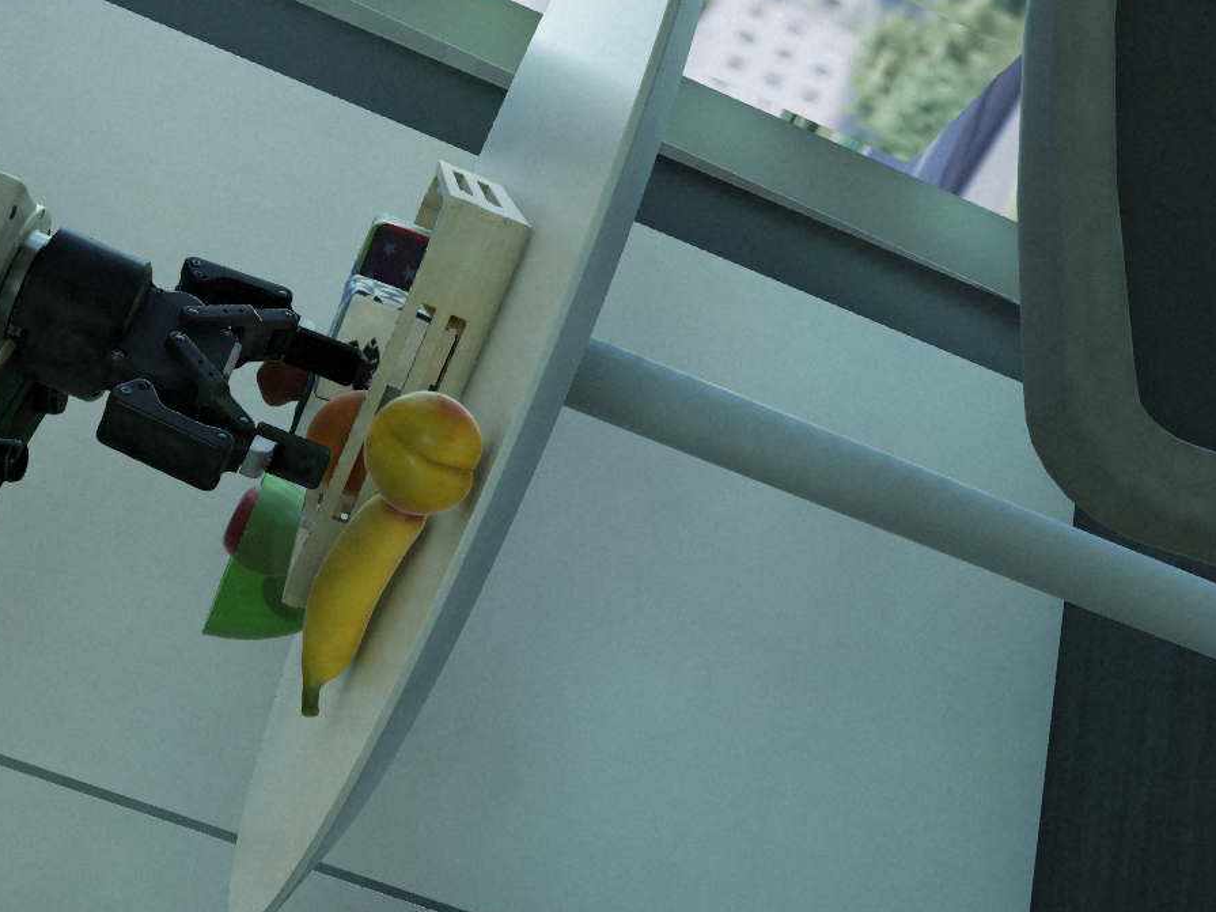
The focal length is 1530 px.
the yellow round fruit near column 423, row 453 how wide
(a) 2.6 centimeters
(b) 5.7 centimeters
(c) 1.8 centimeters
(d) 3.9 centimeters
b
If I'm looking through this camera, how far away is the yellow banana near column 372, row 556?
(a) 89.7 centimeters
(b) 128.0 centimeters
a
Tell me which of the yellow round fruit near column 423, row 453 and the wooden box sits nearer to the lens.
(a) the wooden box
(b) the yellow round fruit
b
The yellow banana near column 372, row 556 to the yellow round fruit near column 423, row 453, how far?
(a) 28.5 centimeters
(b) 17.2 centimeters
b
